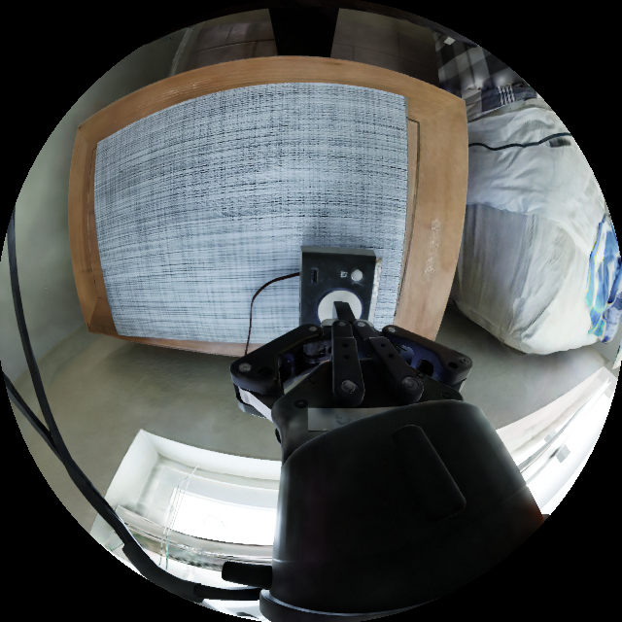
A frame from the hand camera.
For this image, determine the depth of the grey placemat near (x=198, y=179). around 195 mm
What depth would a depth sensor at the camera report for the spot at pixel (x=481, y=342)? around 547 mm
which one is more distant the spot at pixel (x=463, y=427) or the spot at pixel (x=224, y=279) the spot at pixel (x=224, y=279)
